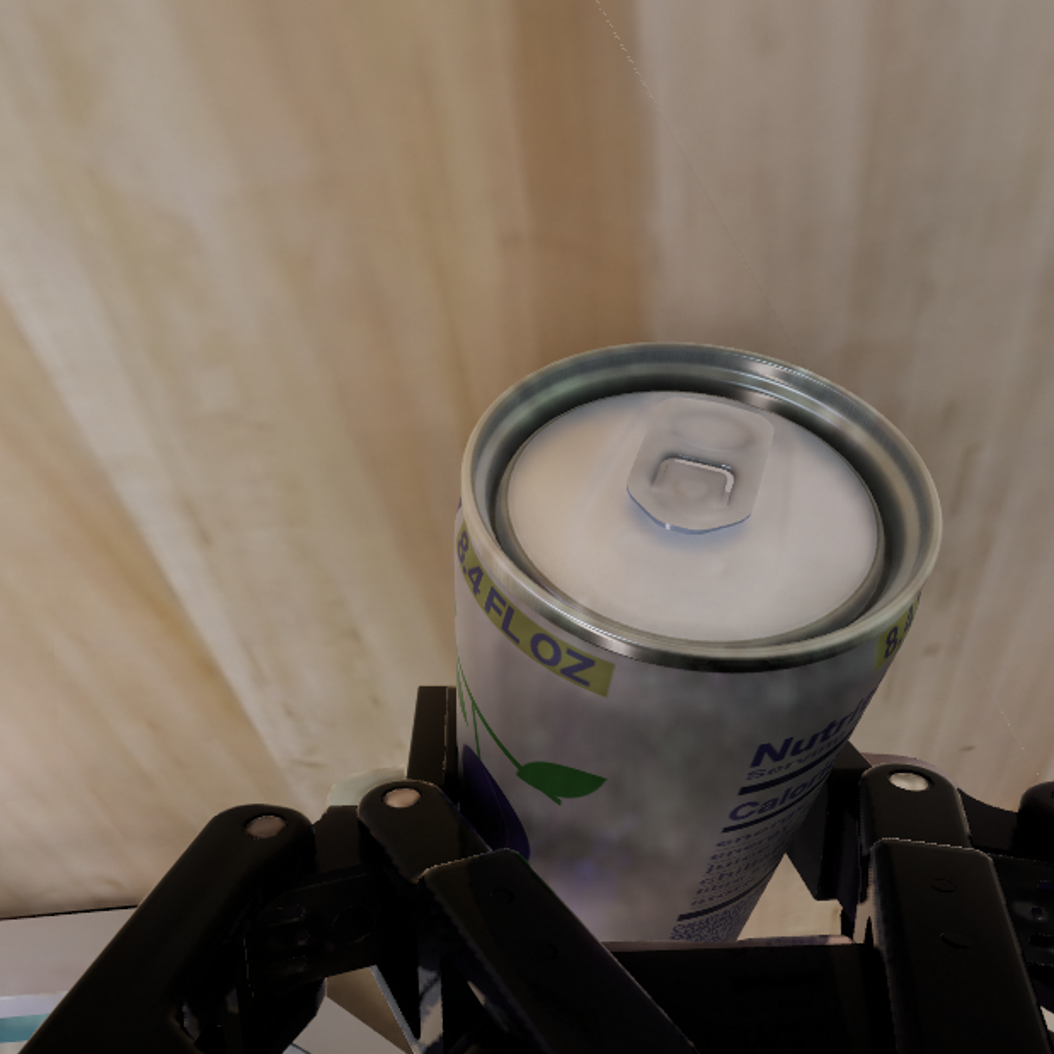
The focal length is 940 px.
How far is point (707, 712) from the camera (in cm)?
9.2
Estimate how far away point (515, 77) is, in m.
0.129
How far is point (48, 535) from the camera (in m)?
0.185
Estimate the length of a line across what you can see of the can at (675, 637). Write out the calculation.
Physical size ≈ 4.9 cm
Endpoints: (456, 515), (851, 736)
Size in pixels = √((851 − 456)² + (736 − 515)²) = 453 px
